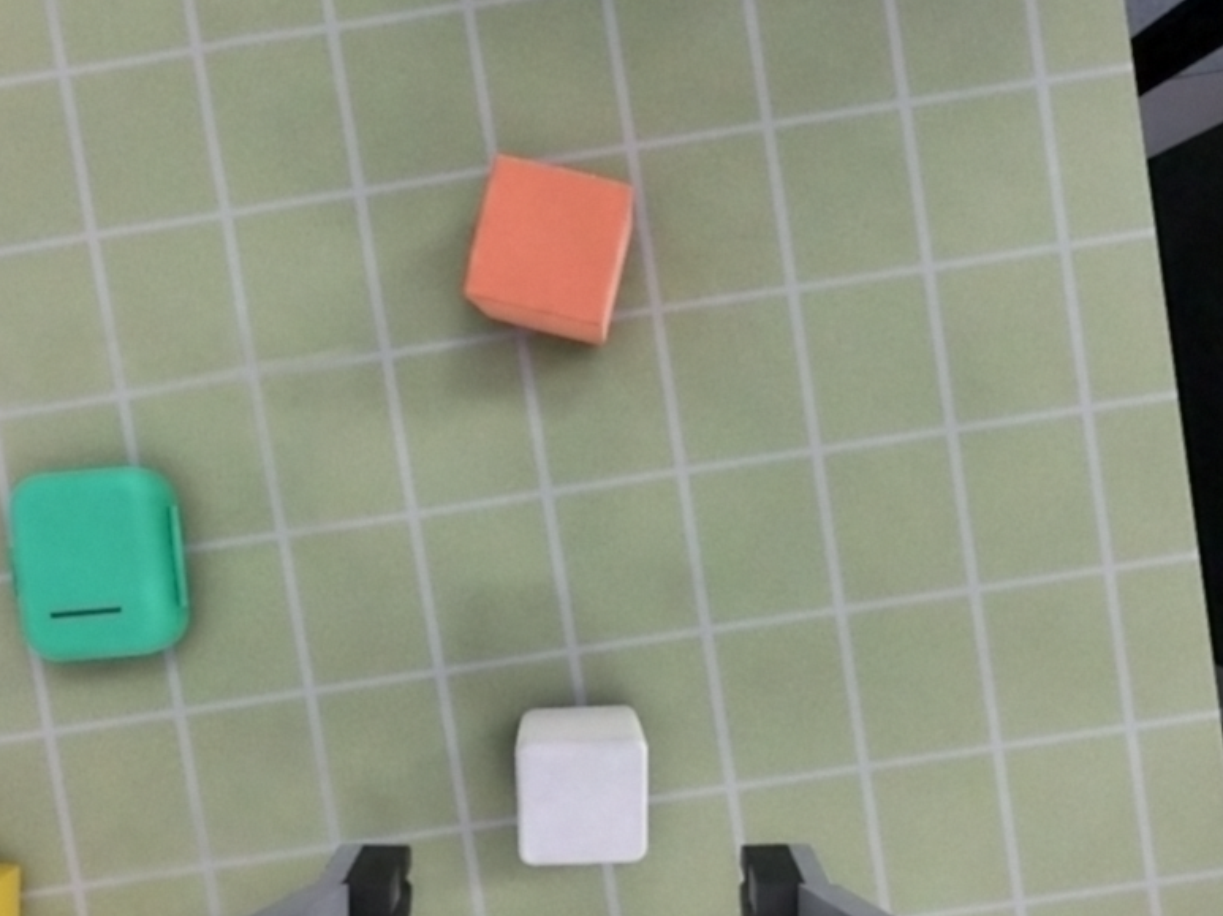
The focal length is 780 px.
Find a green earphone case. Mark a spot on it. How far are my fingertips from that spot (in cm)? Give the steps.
Where the fingertips would meet: pixel (576, 873), depth ≈ 16.9 cm
Green earphone case: pixel (100, 573), depth ≈ 20.8 cm
Ahead = object depth - fingertip depth = 20.8 - 16.9 = 3.9 cm
Right of the fingertips ≈ -12.8 cm
Down from the fingertips ≈ -5.9 cm
Straight-line distance = √(ahead² + right² + down²) = √(3.9² + (-12.8)² + (-5.9)²) = 14.6 cm
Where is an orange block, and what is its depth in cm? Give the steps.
Location: (565, 268)
Edge pixels: (530, 327), (567, 170)
Span in pixels = √((567 - 530)² + (327 - 170)²) = 161 px
True span ≈ 4.2 cm
Distance from the camera = focal length × true span / span in pixels = 780 × 4.2 / 161 = 20.3 cm
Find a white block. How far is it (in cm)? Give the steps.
Location: (595, 779)
Edge pixels: (579, 707), (584, 863)
Span in pixels = √((584 - 579)² + (863 - 707)²) = 156 px
True span ≈ 3.9 cm
Distance from the camera = focal length × true span / span in pixels = 780 × 3.9 / 156 = 19.5 cm
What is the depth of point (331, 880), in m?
0.151
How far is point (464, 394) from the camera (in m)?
0.225
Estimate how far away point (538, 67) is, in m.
0.222
